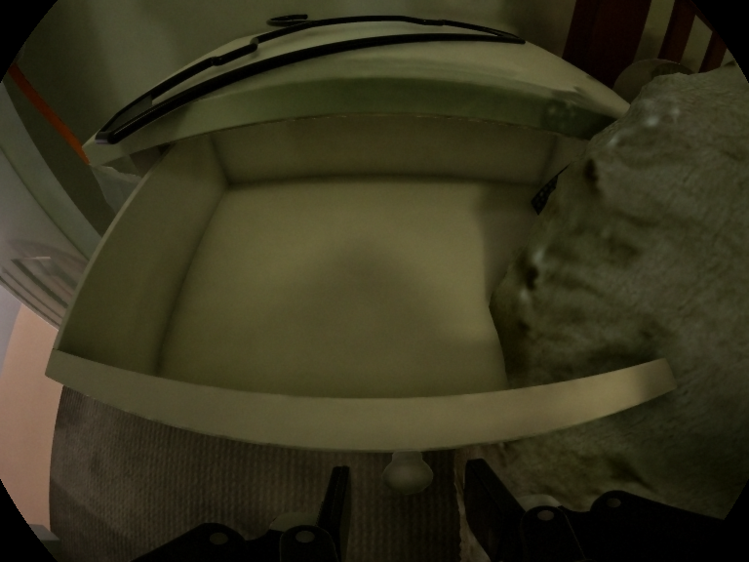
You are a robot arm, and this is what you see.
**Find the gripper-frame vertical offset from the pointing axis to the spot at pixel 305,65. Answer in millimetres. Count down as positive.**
-190

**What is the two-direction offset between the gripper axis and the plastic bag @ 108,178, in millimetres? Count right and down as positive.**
(-350, -223)

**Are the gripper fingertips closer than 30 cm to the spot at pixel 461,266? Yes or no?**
Yes.

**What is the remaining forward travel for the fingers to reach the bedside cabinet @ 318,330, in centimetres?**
5.7

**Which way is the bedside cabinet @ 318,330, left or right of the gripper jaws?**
left

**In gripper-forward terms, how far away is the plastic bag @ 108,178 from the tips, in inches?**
5.1

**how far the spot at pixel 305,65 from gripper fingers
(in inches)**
7.7

